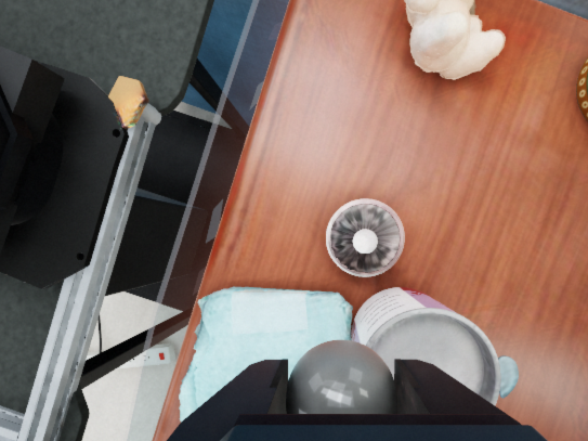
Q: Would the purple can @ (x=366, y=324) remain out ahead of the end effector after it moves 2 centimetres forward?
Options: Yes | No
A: Yes
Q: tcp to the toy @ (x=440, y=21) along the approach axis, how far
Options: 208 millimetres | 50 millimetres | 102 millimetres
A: 50 millimetres
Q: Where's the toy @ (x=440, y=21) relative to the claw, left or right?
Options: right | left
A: right
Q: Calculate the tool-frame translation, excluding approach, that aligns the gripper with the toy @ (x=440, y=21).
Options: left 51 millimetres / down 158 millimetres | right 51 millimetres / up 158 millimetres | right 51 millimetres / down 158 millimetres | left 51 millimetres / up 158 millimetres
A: right 51 millimetres / up 158 millimetres
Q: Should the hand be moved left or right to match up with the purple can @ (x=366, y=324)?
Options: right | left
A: right
